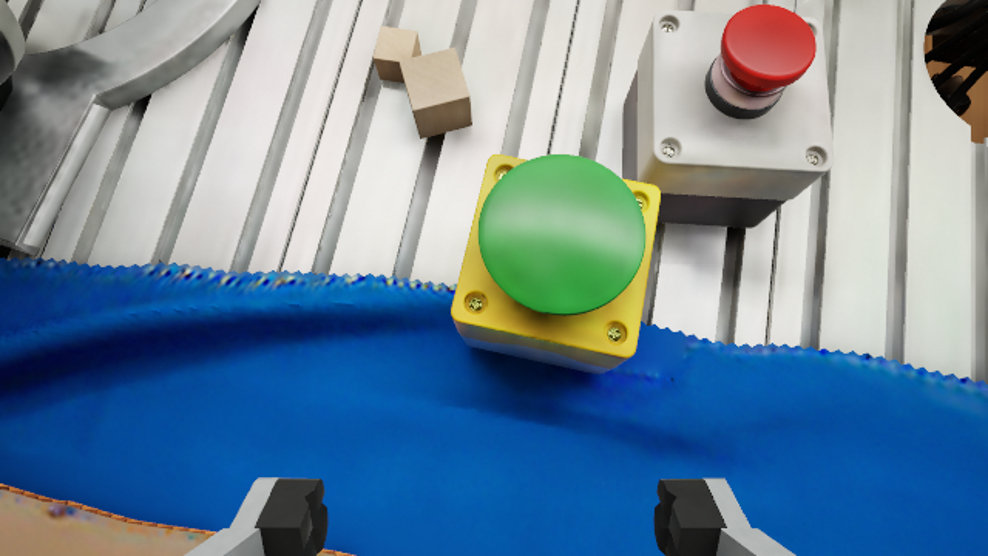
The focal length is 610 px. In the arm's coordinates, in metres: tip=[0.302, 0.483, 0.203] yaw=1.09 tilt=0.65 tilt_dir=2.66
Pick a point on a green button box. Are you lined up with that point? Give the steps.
Green button box: at (530, 249)
Where the gripper would land if lowered vertically: (493, 470)
Error right in the picture ≈ 0.013 m
Error up in the picture ≈ 0.077 m
Picture right, in the arm's axes = (cos(yaw), sin(yaw)) = (cos(1.09), sin(1.09)) = (0.462, 0.887)
Picture up, in the arm's axes = (-sin(yaw), cos(yaw)) = (-0.887, 0.462)
Move = error right · picture right + error up · picture up = 0.013 · (0.462, 0.887) + 0.077 · (-0.887, 0.462) = (-0.062, 0.047) m
Target = tip + move = (0.302, 0.483) + (-0.062, 0.047) = (0.240, 0.530) m
Length of the move = √((-0.062)² + 0.047²) = 0.078 m
Lined up (within 0.02 m)? 0.078 ≥ 0.02, so no
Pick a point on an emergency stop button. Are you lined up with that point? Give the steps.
Emergency stop button: at (744, 111)
Where the gripper would land if lowered vertically: (493, 470)
Error right in the picture ≈ 0.099 m
Error up in the picture ≈ 0.139 m
Picture right, in the arm's axes = (cos(yaw), sin(yaw)) = (cos(1.09), sin(1.09)) = (0.462, 0.887)
Picture up, in the arm's axes = (-sin(yaw), cos(yaw)) = (-0.887, 0.462)
Move = error right · picture right + error up · picture up = 0.099 · (0.462, 0.887) + 0.139 · (-0.887, 0.462) = (-0.078, 0.152) m
Target = tip + move = (0.302, 0.483) + (-0.078, 0.152) = (0.224, 0.635) m
Length of the move = √((-0.078)² + 0.152²) = 0.171 m
Lined up (within 0.02 m)? 0.171 ≥ 0.02, so no
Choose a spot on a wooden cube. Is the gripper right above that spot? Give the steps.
Wooden cube: at (439, 90)
Where the gripper would land if lowered vertically: (493, 470)
Error right in the picture ≈ -0.026 m
Error up in the picture ≈ 0.177 m
Picture right, in the arm's axes = (cos(yaw), sin(yaw)) = (cos(1.09), sin(1.09)) = (0.462, 0.887)
Picture up, in the arm's axes = (-sin(yaw), cos(yaw)) = (-0.887, 0.462)
Move = error right · picture right + error up · picture up = -0.026 · (0.462, 0.887) + 0.177 · (-0.887, 0.462) = (-0.169, 0.059) m
Target = tip + move = (0.302, 0.483) + (-0.169, 0.059) = (0.133, 0.542) m
Length of the move = √((-0.169)² + 0.059²) = 0.179 m
Lined up (within 0.02 m)? 0.179 ≥ 0.02, so no
